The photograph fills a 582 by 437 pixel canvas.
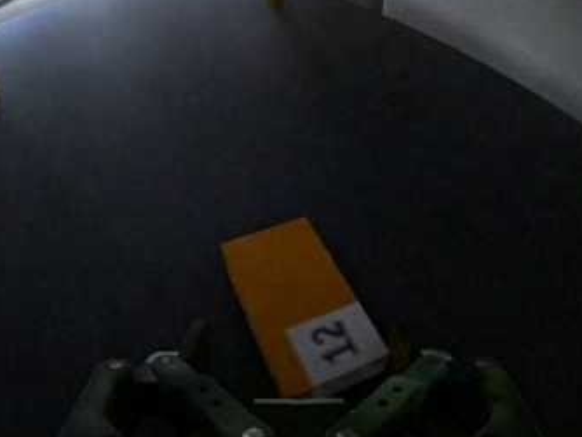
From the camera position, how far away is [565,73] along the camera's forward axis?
455mm

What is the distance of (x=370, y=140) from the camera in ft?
1.098

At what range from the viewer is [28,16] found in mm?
685

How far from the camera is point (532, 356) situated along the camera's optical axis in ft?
0.658

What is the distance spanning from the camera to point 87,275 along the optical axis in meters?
0.245

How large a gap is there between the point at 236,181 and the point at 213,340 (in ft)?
0.410

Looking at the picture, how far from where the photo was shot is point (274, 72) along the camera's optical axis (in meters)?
0.420

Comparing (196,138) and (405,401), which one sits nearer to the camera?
(405,401)

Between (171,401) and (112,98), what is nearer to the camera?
(171,401)

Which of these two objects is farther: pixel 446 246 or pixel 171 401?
pixel 446 246

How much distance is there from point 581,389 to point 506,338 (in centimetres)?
5.5

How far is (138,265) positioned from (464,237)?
0.209 meters

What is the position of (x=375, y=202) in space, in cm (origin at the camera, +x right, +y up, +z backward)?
(5.7, 1.1, -28.5)

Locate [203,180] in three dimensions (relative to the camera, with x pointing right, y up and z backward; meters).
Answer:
(-0.064, 0.028, -0.304)

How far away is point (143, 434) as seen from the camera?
0.179m

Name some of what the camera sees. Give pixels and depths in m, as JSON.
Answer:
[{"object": "orange carton", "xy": [309, 345], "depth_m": 0.189}]

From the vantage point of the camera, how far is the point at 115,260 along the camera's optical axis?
9.99 inches

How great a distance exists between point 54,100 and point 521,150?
1.555 feet
